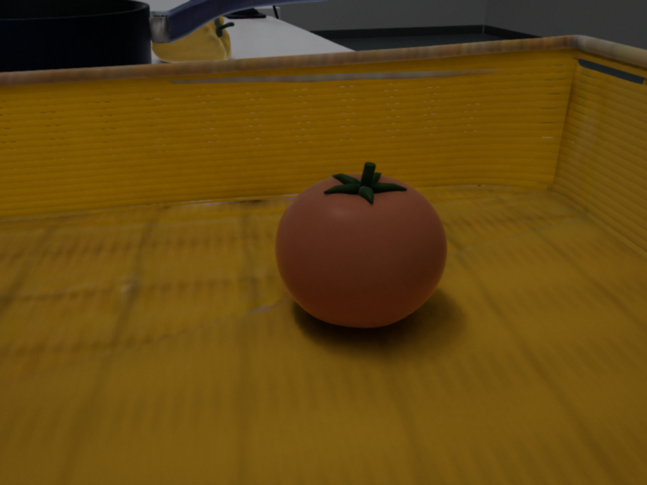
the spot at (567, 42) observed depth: 12.7 inches.
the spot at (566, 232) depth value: 10.6 inches.
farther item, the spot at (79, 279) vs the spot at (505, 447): The spot at (79, 279).
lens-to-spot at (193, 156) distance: 11.5 inches.
